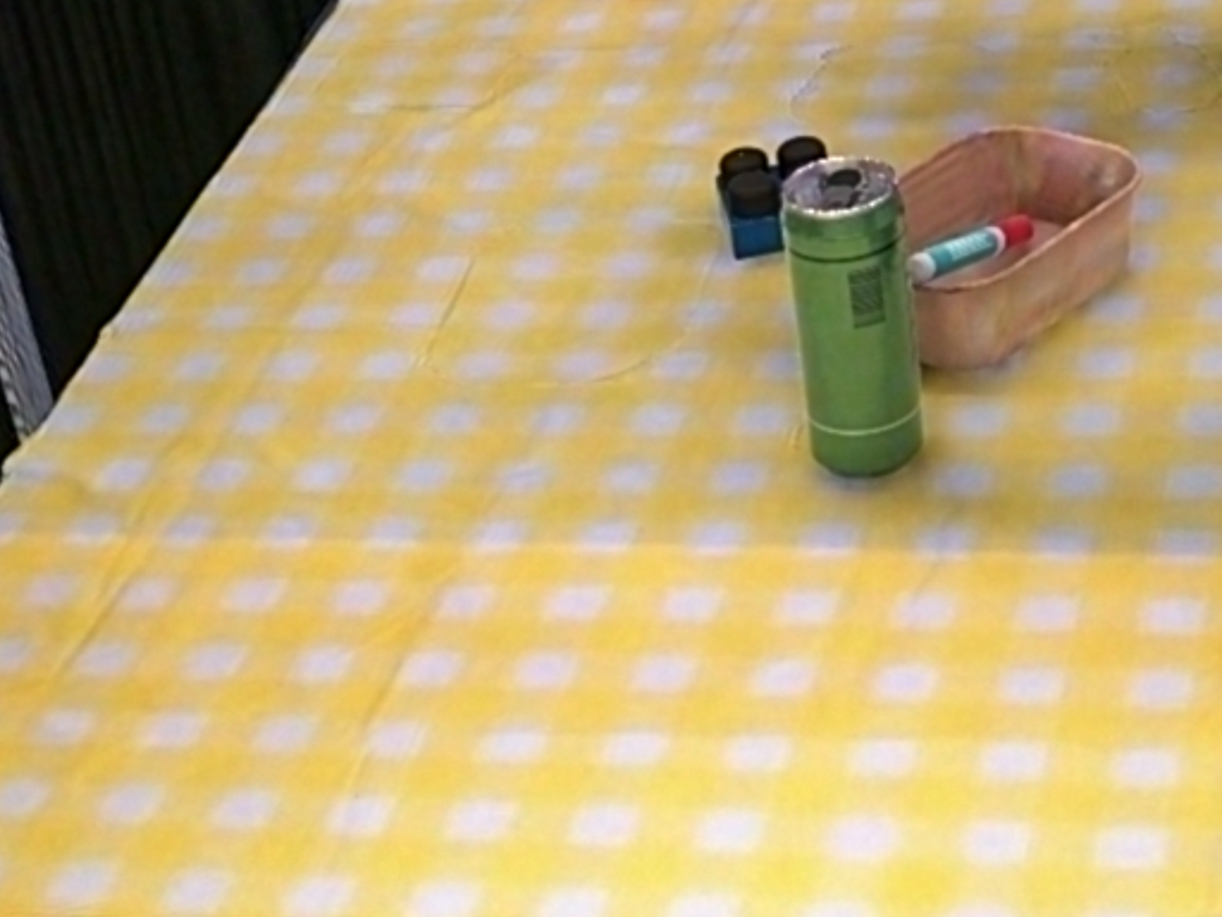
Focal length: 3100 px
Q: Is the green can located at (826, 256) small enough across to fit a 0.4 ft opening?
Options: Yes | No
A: Yes
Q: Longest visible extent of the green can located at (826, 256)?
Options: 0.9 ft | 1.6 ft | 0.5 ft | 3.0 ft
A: 0.5 ft
